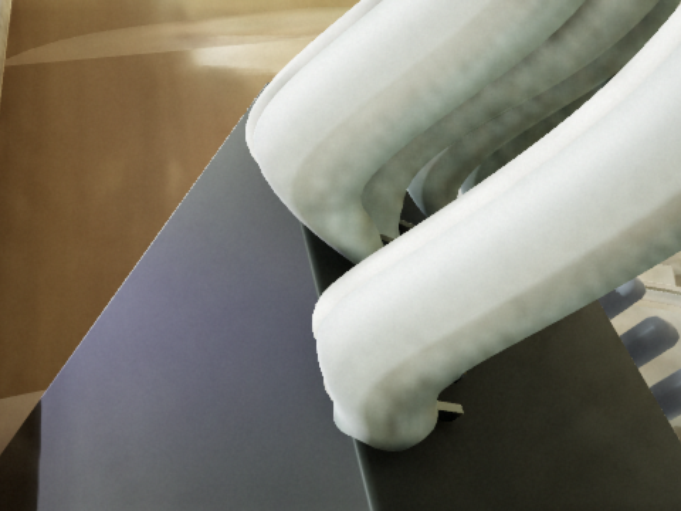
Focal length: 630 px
Estimate how far the spot at pixel 237,271 lies from the spot at pixel 244,406 in the physical scene. Answer in millimetres. Answer in JSON.
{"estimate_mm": 33}

Need depth of the spot at pixel 440,364 from the camera. Answer in millimetres. Answer in JSON.
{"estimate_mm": 79}

Relative to the spot at pixel 548,12, how far back does the spot at pixel 379,179 sit, in millimetres? Answer in JSON.
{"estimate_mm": 35}

What is the distance between the spot at pixel 548,12 and the spot at pixel 473,100, measured point to point, in millimetres? Answer in JSON.
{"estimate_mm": 26}

How far is the spot at pixel 375,310 from me, looking through this camera, in millimetres? Answer in JSON.
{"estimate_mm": 77}

Not the pixel distance, the real one: how far is the spot at pixel 375,310 from the spot at pixel 379,179, in millimetres? Answer in JSON.
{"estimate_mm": 53}

